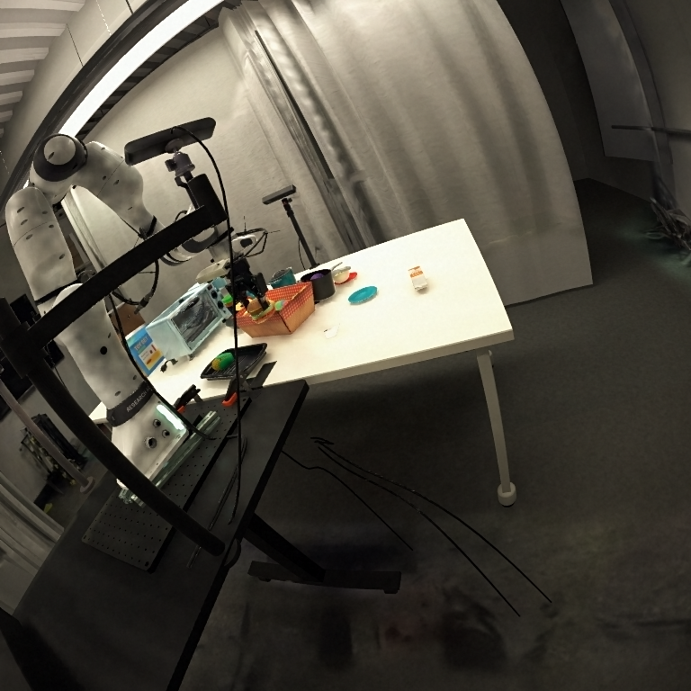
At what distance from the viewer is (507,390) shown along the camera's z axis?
149.1 centimetres

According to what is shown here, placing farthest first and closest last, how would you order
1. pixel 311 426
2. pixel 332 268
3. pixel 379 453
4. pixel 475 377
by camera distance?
pixel 311 426, pixel 475 377, pixel 379 453, pixel 332 268

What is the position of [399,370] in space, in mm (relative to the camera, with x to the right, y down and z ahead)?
(318, 147, 2006)

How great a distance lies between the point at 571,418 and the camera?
1187 millimetres

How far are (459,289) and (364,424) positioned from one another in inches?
42.45

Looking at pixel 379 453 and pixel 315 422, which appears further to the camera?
pixel 315 422

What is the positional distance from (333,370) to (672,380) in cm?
150.2

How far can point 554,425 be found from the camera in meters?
1.210

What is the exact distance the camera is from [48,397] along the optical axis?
257 mm

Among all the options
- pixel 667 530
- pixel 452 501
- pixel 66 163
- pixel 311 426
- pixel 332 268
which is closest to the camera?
pixel 66 163

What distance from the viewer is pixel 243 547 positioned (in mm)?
1342

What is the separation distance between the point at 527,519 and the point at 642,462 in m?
0.501

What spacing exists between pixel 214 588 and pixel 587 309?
7.030ft

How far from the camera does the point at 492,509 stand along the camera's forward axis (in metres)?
1.056

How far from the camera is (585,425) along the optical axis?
3.700 ft

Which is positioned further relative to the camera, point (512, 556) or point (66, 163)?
point (512, 556)

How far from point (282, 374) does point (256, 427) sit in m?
0.218

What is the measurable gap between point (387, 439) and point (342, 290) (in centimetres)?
78.8

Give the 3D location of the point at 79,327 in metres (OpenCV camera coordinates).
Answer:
(-0.454, -0.032, 0.458)

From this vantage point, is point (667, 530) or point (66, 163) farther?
point (667, 530)

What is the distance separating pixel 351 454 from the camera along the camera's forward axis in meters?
1.600

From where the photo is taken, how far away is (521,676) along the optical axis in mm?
533

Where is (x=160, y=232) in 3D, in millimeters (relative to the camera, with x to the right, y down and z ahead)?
(-195, -119, 310)
